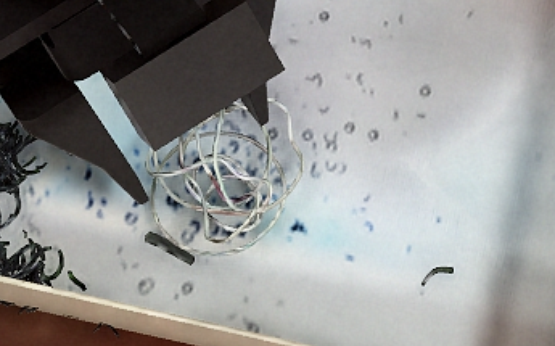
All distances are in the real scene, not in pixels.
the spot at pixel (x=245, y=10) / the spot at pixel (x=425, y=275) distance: 7.1 inches
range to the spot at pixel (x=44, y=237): 33.5 inches
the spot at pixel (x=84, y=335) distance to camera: 33.4 inches
